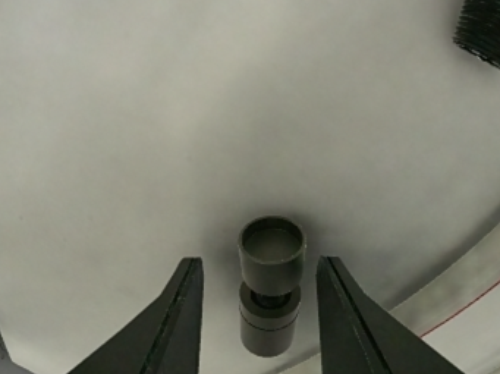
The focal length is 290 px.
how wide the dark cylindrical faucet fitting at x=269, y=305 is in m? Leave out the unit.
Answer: 0.026
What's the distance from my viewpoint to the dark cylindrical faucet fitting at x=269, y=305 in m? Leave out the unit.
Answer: 0.115
